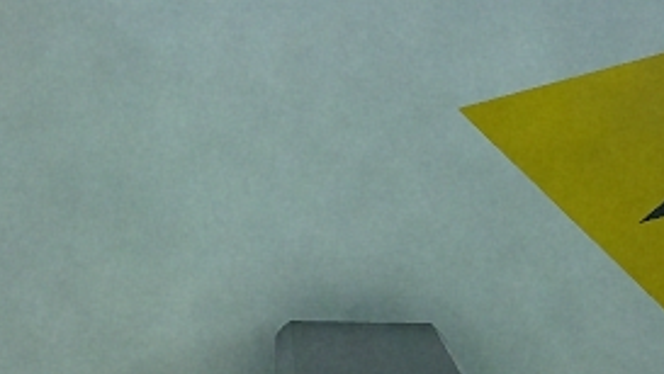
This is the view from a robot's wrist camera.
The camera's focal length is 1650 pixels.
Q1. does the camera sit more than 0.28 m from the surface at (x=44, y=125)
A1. No.

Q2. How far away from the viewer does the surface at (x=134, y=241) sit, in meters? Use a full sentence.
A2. From the viewpoint of this photo, the surface at (x=134, y=241) is 0.117 m away.

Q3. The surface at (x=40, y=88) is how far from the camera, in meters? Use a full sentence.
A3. The surface at (x=40, y=88) lies at roughly 0.116 m from the camera.

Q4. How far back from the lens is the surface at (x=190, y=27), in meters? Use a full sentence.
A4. Along the camera's viewing axis, the surface at (x=190, y=27) is 0.116 m out.

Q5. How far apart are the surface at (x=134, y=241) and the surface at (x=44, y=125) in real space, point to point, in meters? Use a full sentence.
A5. The distance of the surface at (x=134, y=241) from the surface at (x=44, y=125) is about 0.010 m.

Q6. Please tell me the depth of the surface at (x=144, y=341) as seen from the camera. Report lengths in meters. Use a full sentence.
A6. Judging by eye, the surface at (x=144, y=341) is 0.117 m from the camera.

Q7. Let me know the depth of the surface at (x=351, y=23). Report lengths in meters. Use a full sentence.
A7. The distance from the camera to the surface at (x=351, y=23) is 0.116 m.

